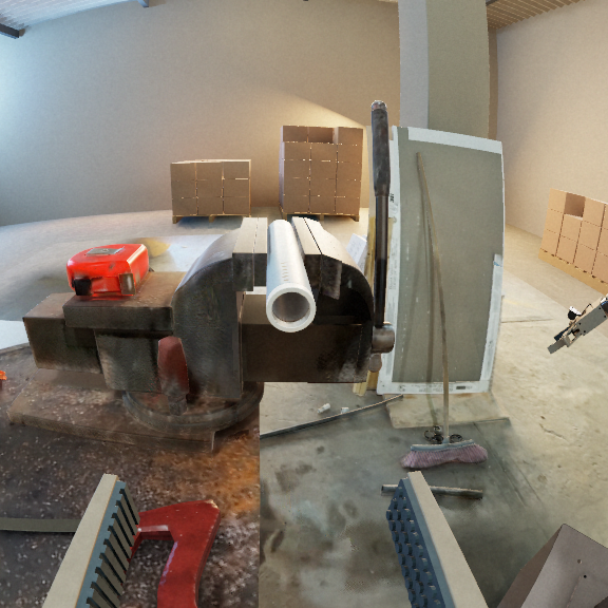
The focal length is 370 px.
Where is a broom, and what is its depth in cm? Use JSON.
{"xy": [454, 452], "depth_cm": 116.6}
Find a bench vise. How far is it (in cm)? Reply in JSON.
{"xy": [195, 366], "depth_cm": 32.9}
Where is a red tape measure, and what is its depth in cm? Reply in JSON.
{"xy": [82, 272], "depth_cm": 30.8}
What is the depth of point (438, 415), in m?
1.42
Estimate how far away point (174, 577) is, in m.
0.18
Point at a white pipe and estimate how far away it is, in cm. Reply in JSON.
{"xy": [309, 315], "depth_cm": 19.7}
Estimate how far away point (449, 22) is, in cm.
115.3
